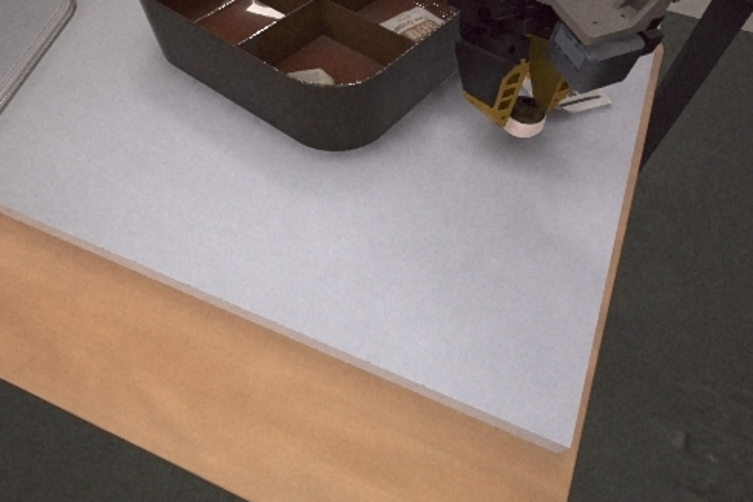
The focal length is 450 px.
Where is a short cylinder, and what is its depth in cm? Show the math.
Pixel: (525, 125)
Edges: (518, 137), (535, 99)
Size in pixels = √((535 − 518)² + (137 − 99)²) = 42 px
Real size ≈ 3.6 cm
Depth = focal length × real size / size in pixels = 450 × 3.6 / 42 = 38.6 cm
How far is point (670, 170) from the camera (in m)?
1.220
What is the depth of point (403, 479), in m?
0.270
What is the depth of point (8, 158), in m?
0.359
